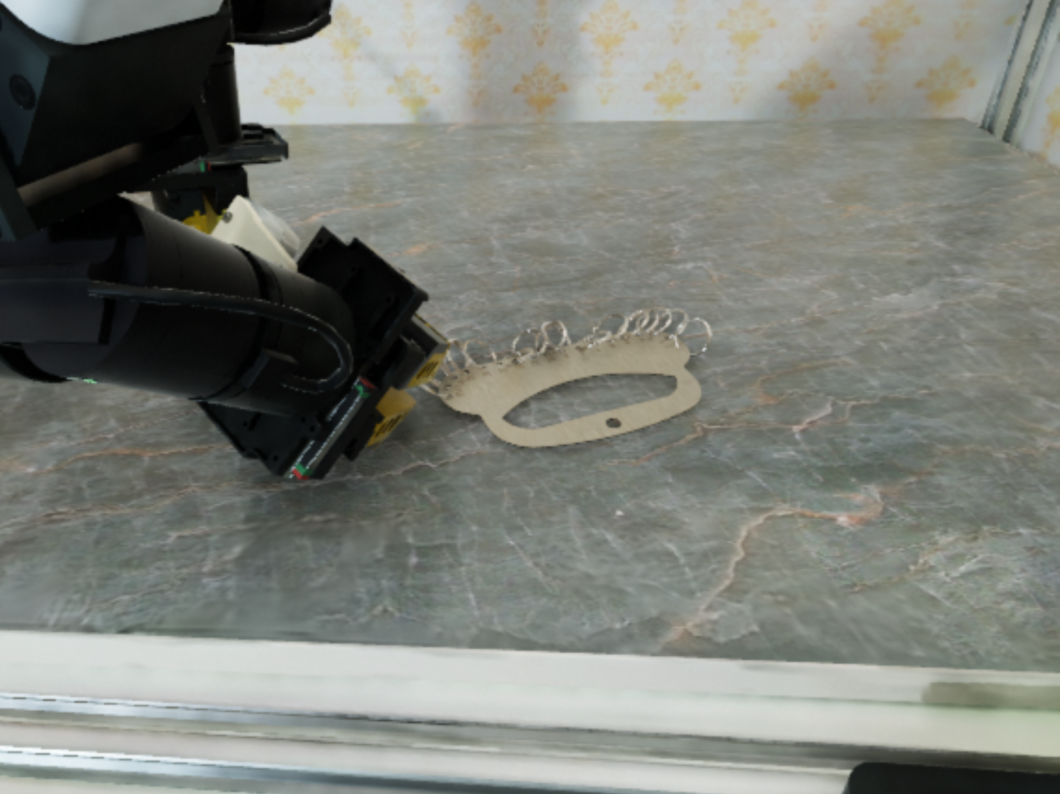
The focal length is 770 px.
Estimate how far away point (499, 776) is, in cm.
25.2
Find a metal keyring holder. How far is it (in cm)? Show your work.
Position in the image: (490, 387)
Edge pixels: (440, 399), (684, 366)
Apparent size = sqrt((684 - 440)^2 + (399 - 366)^2) = 246 px
True size ≈ 14.1 cm
Distance from the camera = focal length * true size / apparent size = 770 * 14.1 / 246 = 44.1 cm
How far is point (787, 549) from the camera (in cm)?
32.7
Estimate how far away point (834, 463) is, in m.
0.37
